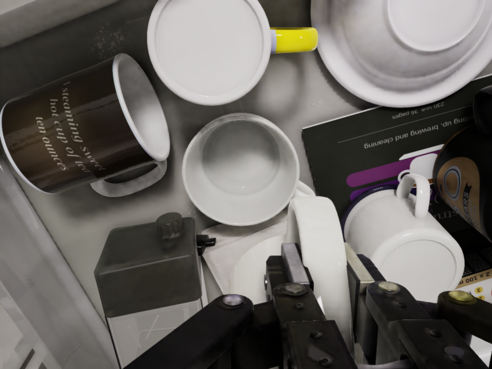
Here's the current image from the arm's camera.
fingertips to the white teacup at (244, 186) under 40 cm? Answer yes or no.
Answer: yes
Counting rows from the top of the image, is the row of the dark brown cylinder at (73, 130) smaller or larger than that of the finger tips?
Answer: The row number is smaller for the dark brown cylinder at (73, 130).
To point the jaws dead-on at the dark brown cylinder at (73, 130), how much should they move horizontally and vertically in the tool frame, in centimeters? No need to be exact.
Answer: Aligning the claw with the dark brown cylinder at (73, 130) in the gripper's own frame takes 15 cm to the left and 4 cm up.
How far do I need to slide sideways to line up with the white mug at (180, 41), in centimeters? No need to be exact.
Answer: It comes to 7 cm to the left.
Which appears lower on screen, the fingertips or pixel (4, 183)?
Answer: In the image, the fingertips appear lower than pixel (4, 183).
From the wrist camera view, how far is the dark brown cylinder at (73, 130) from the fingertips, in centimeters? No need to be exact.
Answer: The dark brown cylinder at (73, 130) is 21 cm away.
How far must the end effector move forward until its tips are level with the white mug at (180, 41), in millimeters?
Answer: That'd be 125 mm.
